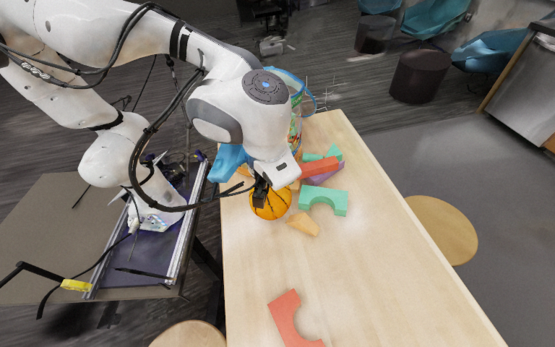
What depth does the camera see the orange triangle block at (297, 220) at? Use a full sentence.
From where the picture was taken, the orange triangle block at (297, 220) is about 683 mm away.
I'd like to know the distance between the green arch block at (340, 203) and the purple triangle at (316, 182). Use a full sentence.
As the crow flies, the green arch block at (340, 203) to the purple triangle at (316, 182) is 117 mm.
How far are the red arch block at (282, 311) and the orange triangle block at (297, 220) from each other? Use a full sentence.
The segment joining the red arch block at (282, 311) and the orange triangle block at (297, 220) has a length of 241 mm.
